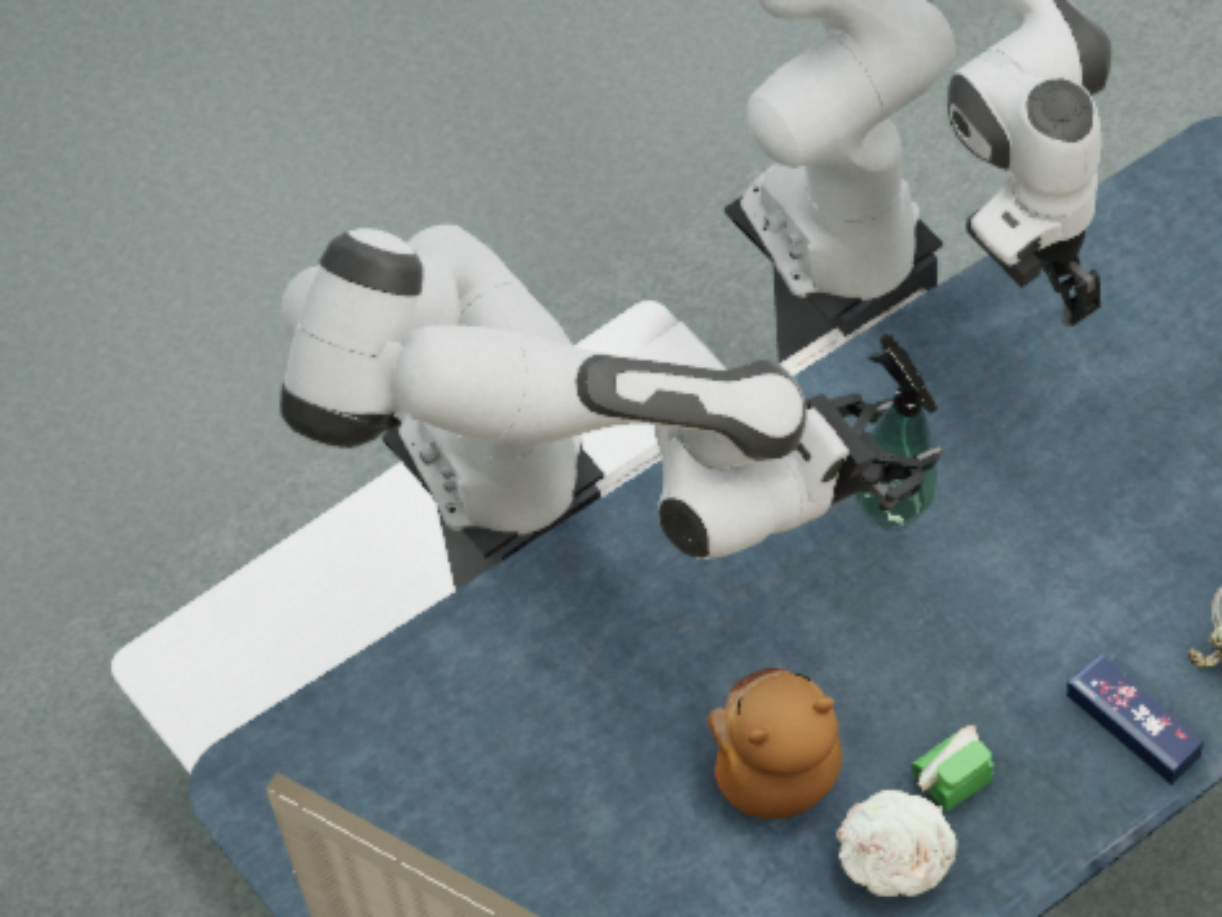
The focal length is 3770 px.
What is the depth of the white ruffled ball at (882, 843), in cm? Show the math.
Physical size ≈ 12.1 cm
Opposite edges: (841, 843), (954, 843)
Size in pixels = 954 - 841 = 113 px
Distance from the camera = focal length × physical size / size in pixels = 3770 × 12.1 / 113 = 403.7 cm
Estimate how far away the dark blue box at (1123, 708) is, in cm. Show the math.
Physical size ≈ 16.1 cm
Opposite edges: (1079, 671), (1190, 766)
Size in pixels = √((1190 - 1079)² + (766 - 671)²) = 146 px
Distance from the camera = focal length × physical size / size in pixels = 3770 × 16.1 / 146 = 415.7 cm
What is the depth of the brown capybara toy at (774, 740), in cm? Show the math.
Physical size ≈ 16.5 cm
Opposite edges: (764, 668), (786, 817)
Size in pixels = √((786 - 764)² + (817 - 668)²) = 151 px
Distance from the camera = focal length × physical size / size in pixels = 3770 × 16.5 / 151 = 412.0 cm
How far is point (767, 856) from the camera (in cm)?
408.9
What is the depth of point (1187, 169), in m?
4.502
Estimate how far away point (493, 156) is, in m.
5.449
